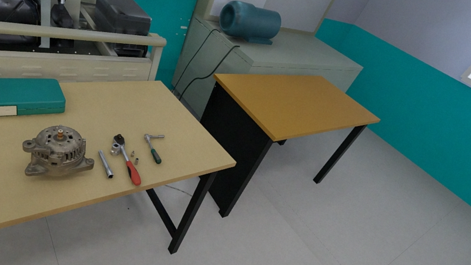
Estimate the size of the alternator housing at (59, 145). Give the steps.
True span ≈ 13.0 cm
Endpoints: (38, 134), (80, 157)
Span in pixels = sqrt((80 - 38)^2 + (157 - 134)^2) = 48 px
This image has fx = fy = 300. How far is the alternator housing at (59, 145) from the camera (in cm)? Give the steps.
Distance from the camera = focal length * true span / span in pixels = 300 * 13.0 / 48 = 81.2 cm
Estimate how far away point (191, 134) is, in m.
1.288
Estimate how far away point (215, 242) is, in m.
1.803
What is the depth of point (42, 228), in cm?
152.5
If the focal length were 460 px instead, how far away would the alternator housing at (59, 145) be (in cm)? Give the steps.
Distance from the camera = focal length * true span / span in pixels = 460 * 13.0 / 48 = 124.6 cm
